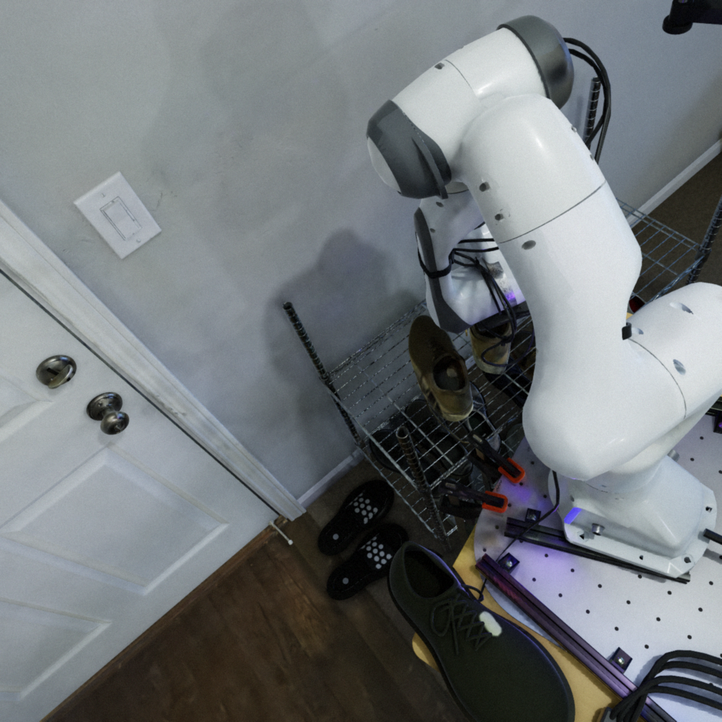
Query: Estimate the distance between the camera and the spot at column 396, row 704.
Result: The spot at column 396, row 704 sits about 5.2 feet away.
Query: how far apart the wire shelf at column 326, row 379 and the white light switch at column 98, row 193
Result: I'd say 2.4 feet.
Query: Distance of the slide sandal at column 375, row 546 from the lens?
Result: The slide sandal at column 375, row 546 sits about 5.7 feet away.
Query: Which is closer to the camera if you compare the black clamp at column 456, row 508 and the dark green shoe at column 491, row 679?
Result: The dark green shoe is closer.
